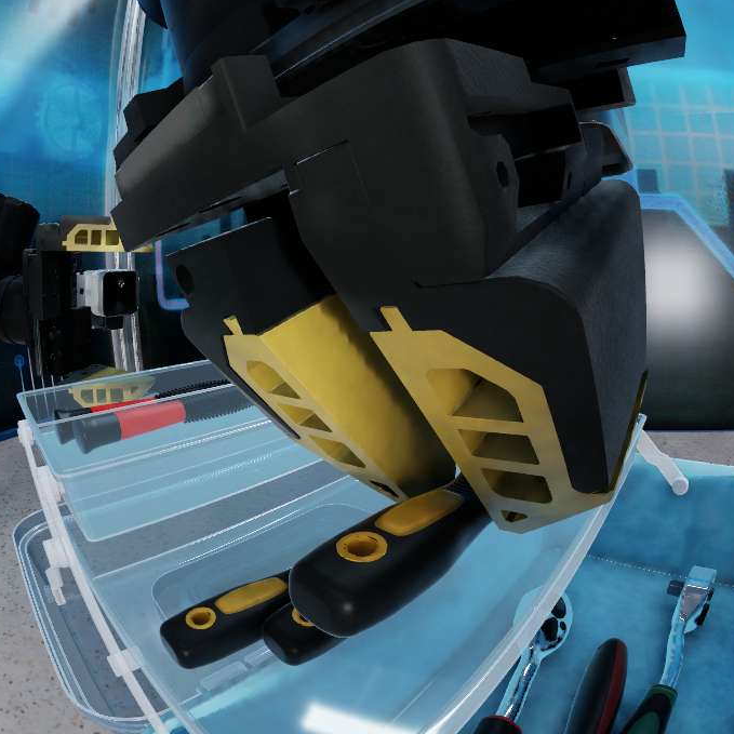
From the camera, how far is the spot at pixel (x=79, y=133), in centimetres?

57.6 cm

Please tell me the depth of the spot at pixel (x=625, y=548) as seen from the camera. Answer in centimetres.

23.0 cm

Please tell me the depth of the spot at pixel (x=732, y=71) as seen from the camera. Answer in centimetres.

32.7 cm

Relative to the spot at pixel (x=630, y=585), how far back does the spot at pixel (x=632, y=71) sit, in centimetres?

17.2 cm

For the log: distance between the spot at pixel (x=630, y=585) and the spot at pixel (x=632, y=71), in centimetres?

51.8 cm

